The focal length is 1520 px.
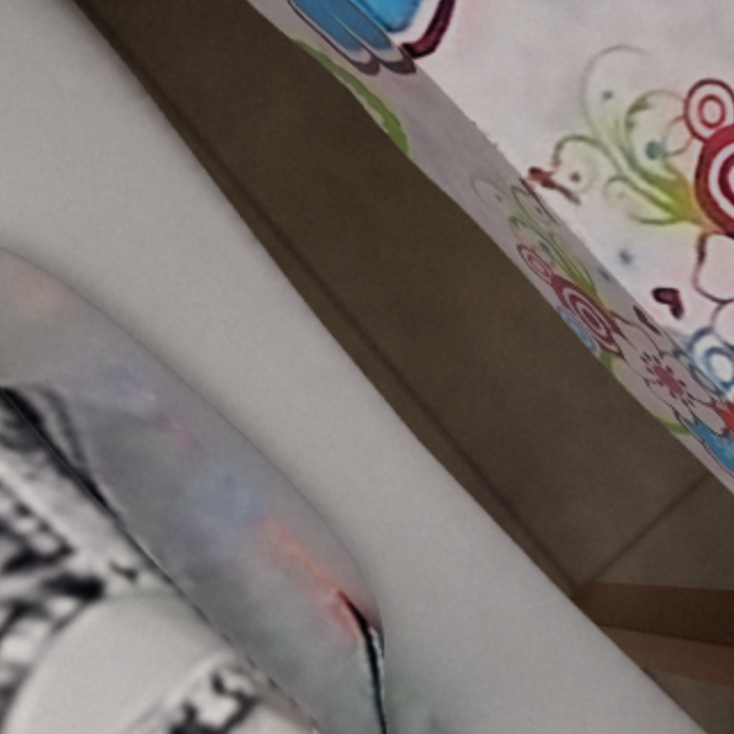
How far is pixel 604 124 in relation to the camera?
412 mm

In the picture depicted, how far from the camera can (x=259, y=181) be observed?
1143 mm

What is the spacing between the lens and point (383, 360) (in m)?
1.140

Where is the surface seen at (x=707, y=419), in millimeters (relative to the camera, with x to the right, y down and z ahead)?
(99, 15, 438)

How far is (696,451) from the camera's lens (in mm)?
477

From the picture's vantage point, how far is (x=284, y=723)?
0.480 m

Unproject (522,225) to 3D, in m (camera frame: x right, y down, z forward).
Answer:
(0.046, -0.042, 0.442)

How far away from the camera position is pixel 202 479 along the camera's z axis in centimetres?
52.7

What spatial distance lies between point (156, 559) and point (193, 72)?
69.0cm

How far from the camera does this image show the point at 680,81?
41.7 cm

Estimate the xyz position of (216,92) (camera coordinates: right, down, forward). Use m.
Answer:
(-0.113, -0.206, 1.147)

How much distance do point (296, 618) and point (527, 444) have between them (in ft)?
2.095

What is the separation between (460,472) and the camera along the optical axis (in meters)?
1.137

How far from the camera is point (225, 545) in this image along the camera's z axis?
52.5cm
